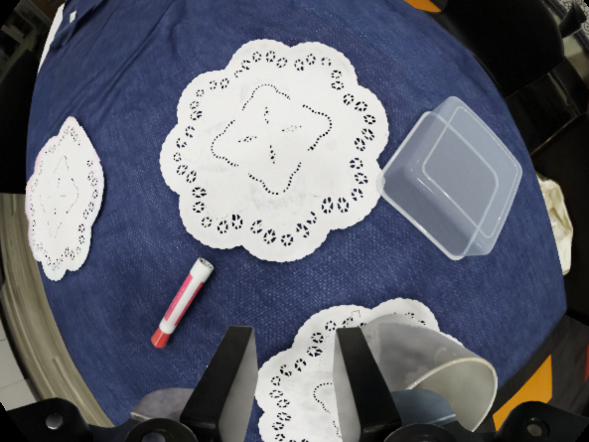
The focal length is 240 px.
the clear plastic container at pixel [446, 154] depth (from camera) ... 177 millimetres
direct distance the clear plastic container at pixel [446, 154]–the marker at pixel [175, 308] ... 291 millimetres
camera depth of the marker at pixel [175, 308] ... 215 millimetres
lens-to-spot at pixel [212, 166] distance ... 239 millimetres
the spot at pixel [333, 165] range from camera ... 237 millimetres
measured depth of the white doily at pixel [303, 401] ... 212 millimetres
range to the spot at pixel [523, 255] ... 222 millimetres
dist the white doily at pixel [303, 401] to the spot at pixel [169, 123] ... 351 millimetres
